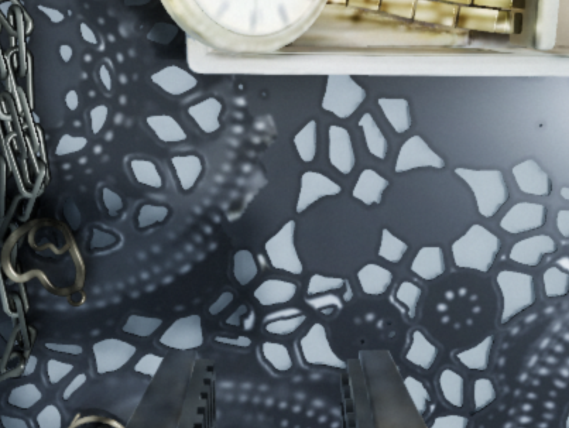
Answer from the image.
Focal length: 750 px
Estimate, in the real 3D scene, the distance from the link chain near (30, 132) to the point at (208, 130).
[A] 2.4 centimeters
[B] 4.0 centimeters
[B] 4.0 centimeters
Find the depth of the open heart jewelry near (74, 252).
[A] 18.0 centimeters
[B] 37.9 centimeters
[A] 18.0 centimeters
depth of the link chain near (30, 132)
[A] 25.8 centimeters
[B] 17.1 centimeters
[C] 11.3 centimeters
[B] 17.1 centimeters
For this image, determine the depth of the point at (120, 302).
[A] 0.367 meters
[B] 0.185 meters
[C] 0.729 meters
[B] 0.185 meters
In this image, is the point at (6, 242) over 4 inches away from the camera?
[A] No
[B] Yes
[B] Yes
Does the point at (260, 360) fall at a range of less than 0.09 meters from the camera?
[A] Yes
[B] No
[B] No
